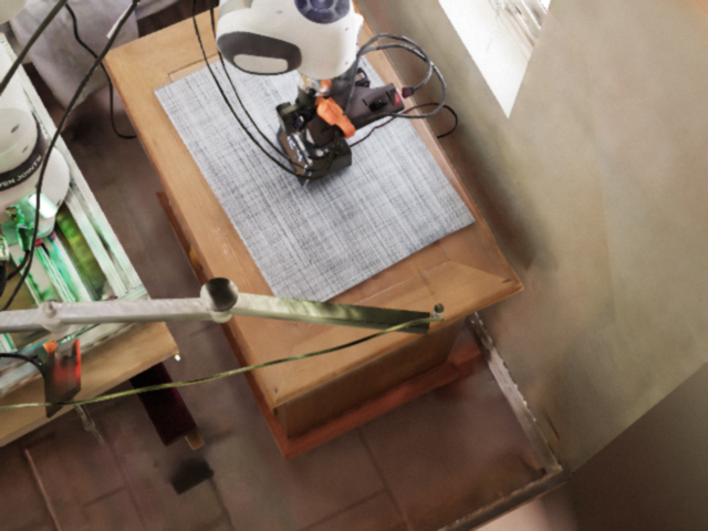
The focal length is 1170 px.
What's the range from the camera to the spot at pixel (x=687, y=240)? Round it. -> The spot at pixel (x=687, y=240) sits about 5 feet away.
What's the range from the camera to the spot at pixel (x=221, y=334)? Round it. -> The spot at pixel (x=221, y=334) sits about 8 feet away.
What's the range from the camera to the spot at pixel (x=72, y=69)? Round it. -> The spot at pixel (x=72, y=69) sits about 7 feet away.
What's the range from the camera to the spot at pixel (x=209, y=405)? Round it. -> The spot at pixel (x=209, y=405) sits about 8 feet away.
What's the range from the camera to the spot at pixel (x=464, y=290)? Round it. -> The spot at pixel (x=464, y=290) sits about 6 feet away.
